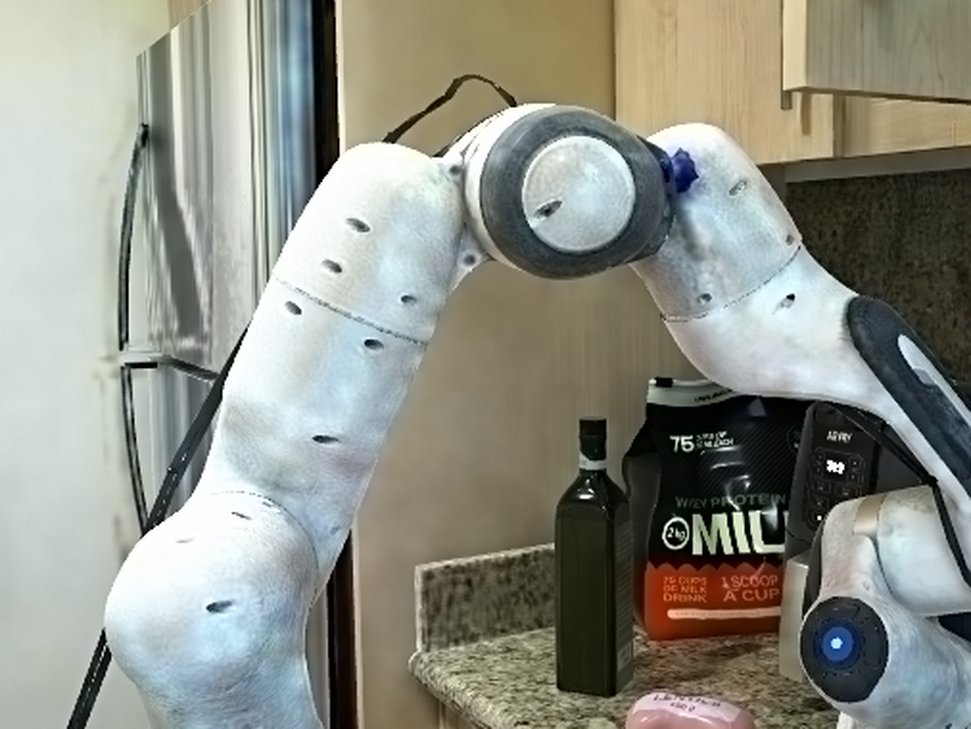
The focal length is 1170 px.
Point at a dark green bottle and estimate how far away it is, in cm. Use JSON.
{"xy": [582, 658], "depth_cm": 129.5}
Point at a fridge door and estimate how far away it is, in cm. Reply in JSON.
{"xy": [206, 281], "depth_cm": 160.6}
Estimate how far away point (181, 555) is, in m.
0.662
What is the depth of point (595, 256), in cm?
68.9
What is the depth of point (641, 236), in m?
0.704
